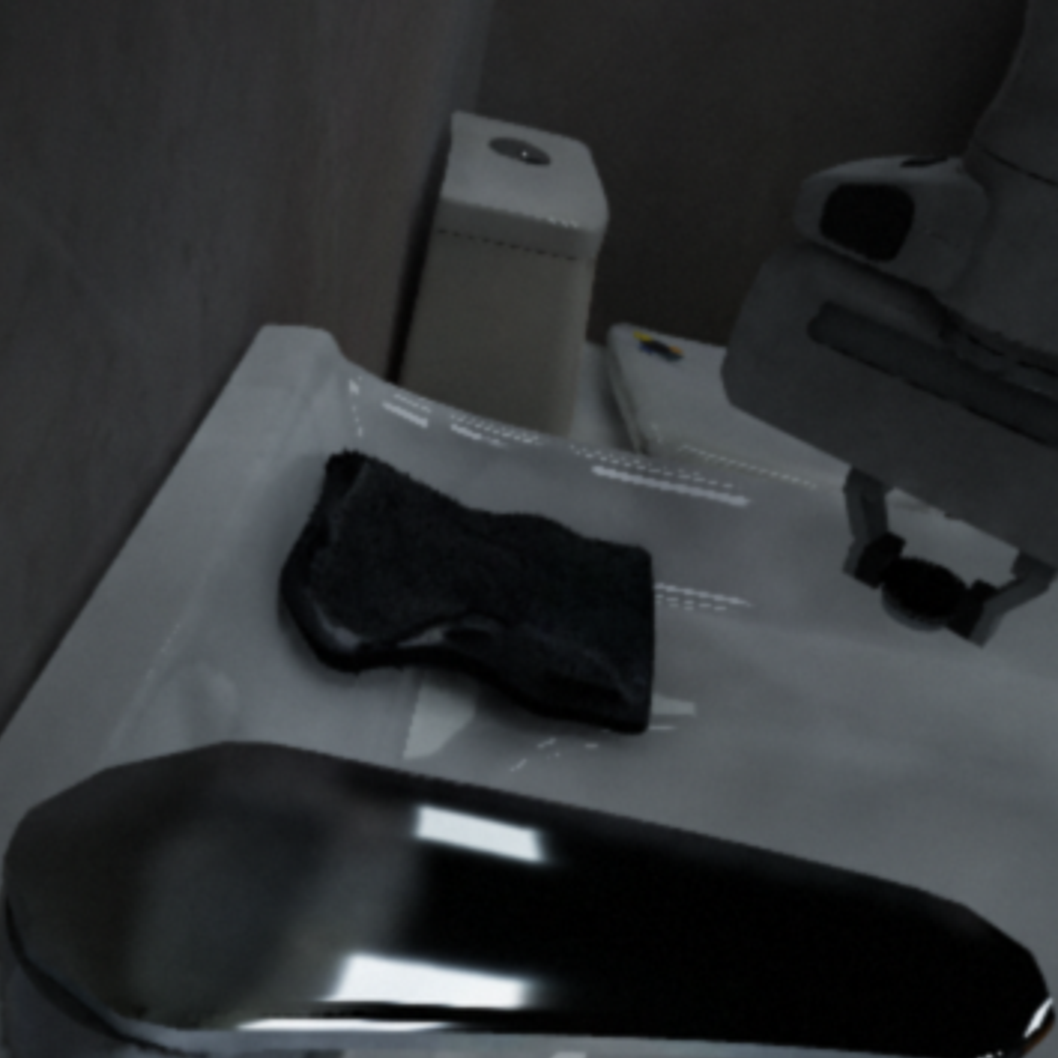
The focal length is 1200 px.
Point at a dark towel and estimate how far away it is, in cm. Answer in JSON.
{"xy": [396, 551], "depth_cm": 43.5}
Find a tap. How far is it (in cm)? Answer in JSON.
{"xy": [440, 910], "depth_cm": 12.9}
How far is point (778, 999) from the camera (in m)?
0.130
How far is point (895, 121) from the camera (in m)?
1.968
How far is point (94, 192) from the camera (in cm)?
30.7
